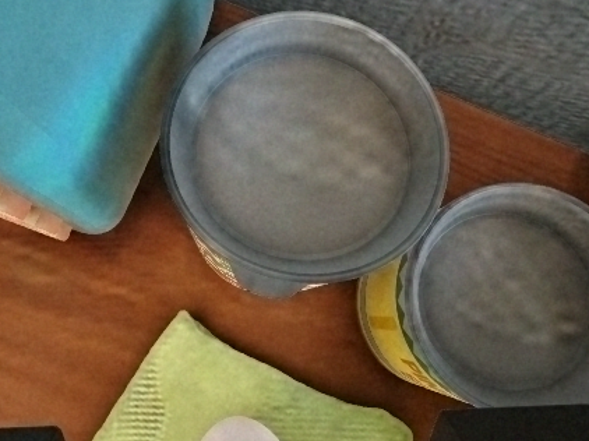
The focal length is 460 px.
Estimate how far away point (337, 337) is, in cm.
18.7
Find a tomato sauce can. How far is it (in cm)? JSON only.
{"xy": [302, 131], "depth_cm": 11.9}
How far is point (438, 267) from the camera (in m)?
0.143
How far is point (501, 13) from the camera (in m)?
0.161
